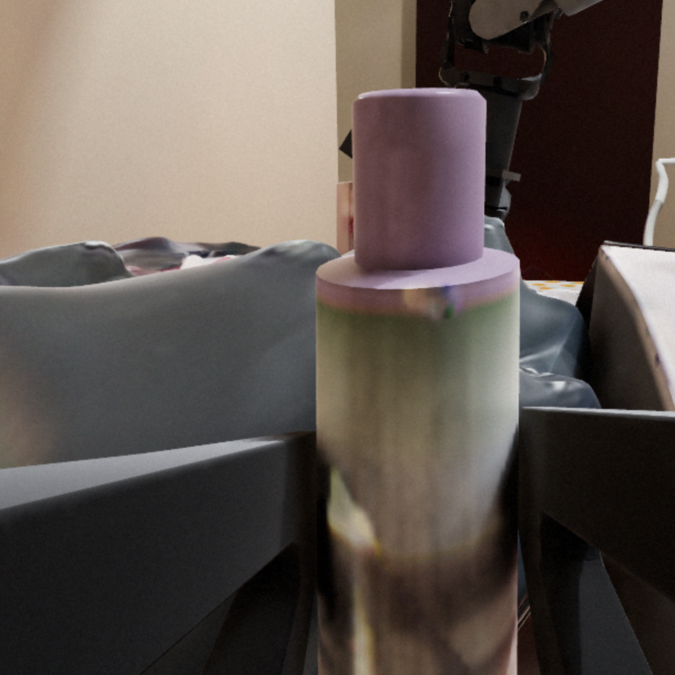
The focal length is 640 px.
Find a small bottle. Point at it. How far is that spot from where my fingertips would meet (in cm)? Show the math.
Where the fingertips would meet: at (418, 472), depth ≈ 7.8 cm
Small bottle: at (437, 509), depth ≈ 6.3 cm
Ahead = object depth − fingertip depth = 6.3 − 7.8 = -1.5 cm
Right of the fingertips ≈ 0.2 cm
Down from the fingertips ≈ -0.1 cm
Distance = √(ahead² + right² + down²) = √((-1.5)² + 0.2² + (-0.1)²) = 1.5 cm
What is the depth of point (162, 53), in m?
1.23
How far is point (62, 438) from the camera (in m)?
0.09
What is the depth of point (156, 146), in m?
1.23
